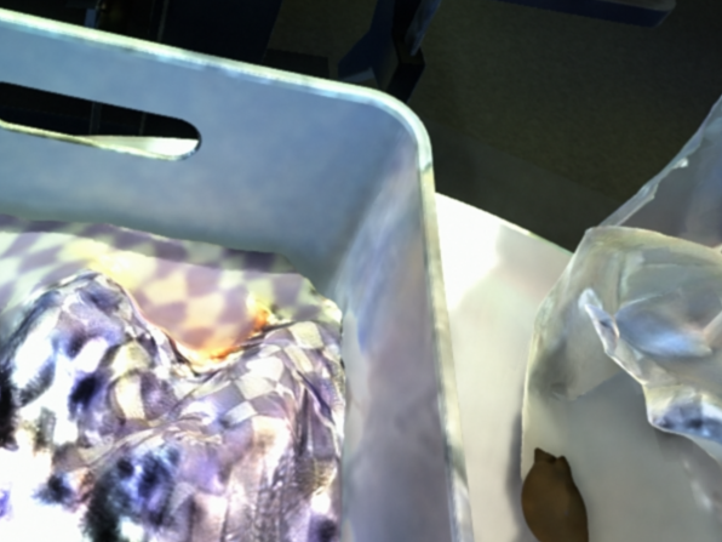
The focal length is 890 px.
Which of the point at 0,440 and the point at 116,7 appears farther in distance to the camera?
the point at 116,7

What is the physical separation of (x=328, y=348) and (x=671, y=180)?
28.3 cm

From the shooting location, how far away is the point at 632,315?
1.102ft

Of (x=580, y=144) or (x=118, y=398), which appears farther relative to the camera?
(x=580, y=144)

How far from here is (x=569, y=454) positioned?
42.1 cm

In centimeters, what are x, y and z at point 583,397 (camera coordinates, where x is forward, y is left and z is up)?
(39.8, -9.7, -5.5)

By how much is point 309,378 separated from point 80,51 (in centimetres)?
17.5

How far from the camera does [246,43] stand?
71.9 cm

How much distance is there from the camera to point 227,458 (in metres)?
0.344

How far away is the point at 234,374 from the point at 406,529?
10.0 centimetres

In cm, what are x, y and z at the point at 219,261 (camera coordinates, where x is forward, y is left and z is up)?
(45.9, 7.4, 0.5)

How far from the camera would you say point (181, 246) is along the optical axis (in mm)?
456

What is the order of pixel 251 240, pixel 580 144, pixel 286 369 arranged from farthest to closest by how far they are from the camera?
pixel 580 144, pixel 251 240, pixel 286 369

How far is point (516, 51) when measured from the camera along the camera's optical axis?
6.522 ft

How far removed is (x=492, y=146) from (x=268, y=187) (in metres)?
1.394

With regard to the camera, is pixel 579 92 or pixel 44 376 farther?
pixel 579 92

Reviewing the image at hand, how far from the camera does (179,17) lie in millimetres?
705

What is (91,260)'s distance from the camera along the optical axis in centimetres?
41.6

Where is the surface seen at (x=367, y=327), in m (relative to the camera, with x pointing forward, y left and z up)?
(0.405, -0.003, -0.026)

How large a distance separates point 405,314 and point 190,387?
0.098 meters

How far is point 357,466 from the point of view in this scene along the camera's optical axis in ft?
1.266

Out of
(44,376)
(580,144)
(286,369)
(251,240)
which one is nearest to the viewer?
(44,376)

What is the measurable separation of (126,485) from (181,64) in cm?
17.7
